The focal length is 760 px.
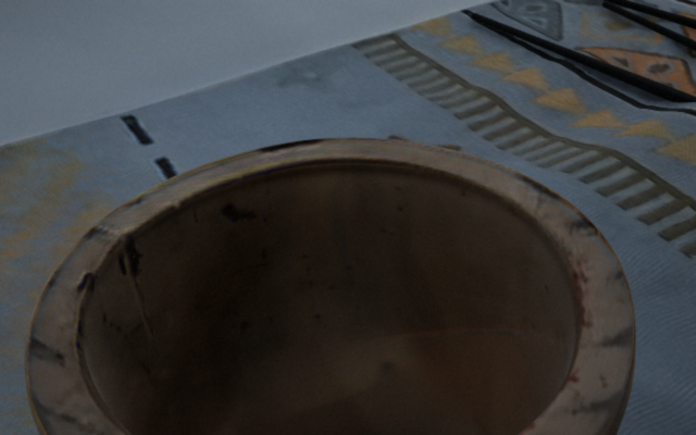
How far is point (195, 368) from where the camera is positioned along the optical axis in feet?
0.57

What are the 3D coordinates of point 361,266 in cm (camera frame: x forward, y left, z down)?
(17.0, -0.3, 1.1)

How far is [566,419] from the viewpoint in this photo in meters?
0.10

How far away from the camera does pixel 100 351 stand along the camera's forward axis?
13.4 cm

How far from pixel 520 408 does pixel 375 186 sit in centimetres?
5.4

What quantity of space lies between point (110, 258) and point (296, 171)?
4.0cm

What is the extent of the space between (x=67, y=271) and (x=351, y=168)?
0.187 ft

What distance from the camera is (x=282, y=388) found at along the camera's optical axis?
0.20 m

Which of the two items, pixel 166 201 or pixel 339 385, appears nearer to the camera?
pixel 166 201

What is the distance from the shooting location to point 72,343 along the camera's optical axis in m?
0.12

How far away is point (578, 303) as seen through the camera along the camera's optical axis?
118 mm

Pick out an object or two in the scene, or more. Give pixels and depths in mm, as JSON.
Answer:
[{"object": "black chopstick", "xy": [658, 89], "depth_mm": 403}]

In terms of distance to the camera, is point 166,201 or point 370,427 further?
point 370,427

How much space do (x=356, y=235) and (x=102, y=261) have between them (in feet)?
0.18

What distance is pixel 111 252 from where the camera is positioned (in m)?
0.14

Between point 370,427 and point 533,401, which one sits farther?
point 370,427

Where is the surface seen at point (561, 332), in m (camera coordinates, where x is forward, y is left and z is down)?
(0.127, -0.036, 0.019)

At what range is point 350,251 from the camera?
0.551ft
